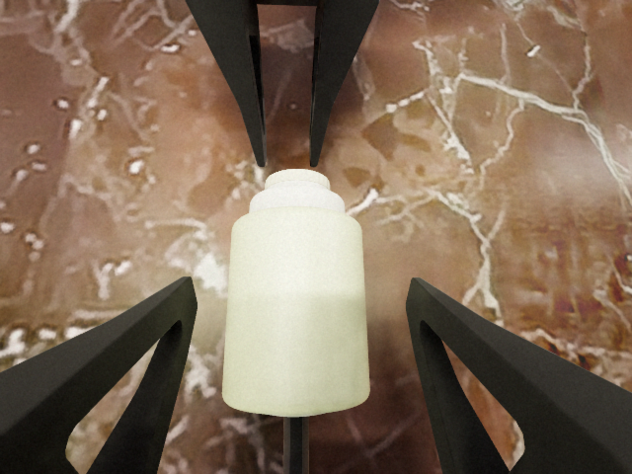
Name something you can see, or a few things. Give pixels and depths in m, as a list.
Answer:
- cream pencil sharpener [312, 261]: 0.097 m

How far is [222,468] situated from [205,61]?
0.756 ft

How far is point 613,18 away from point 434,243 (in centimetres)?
22.4

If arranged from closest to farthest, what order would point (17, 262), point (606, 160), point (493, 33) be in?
1. point (17, 262)
2. point (606, 160)
3. point (493, 33)

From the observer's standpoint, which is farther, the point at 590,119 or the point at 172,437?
the point at 590,119

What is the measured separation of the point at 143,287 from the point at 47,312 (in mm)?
48

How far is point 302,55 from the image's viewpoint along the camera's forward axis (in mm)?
219

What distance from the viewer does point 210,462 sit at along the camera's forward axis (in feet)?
0.505

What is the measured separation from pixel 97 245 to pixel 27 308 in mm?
44

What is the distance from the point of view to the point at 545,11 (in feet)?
0.781

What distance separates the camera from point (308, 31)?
22.5 cm

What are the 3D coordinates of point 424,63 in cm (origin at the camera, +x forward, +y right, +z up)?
(22.1, 7.2, 11.5)

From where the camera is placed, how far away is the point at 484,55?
0.225m

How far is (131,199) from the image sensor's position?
18.7 centimetres

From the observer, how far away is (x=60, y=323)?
16.8 cm

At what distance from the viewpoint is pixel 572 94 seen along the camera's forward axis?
8.62 inches

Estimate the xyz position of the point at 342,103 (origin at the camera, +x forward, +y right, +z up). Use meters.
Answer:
(0.210, 0.017, 0.085)

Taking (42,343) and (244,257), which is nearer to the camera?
(244,257)
